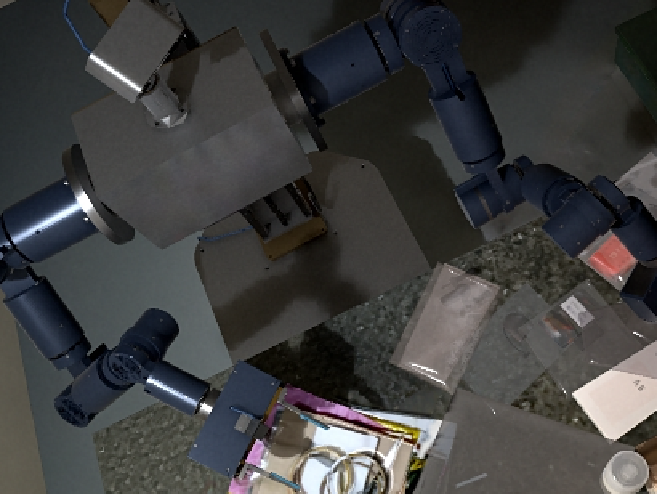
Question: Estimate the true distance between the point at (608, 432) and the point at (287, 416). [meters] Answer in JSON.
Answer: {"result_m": 0.52}

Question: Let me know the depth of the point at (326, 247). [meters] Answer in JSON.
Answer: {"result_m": 1.89}

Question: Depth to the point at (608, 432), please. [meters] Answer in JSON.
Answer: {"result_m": 1.15}

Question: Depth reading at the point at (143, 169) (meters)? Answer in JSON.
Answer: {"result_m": 1.10}

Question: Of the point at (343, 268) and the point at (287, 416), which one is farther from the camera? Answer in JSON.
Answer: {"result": "point at (343, 268)"}

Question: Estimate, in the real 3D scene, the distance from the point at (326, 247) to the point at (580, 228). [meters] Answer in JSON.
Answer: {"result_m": 0.95}

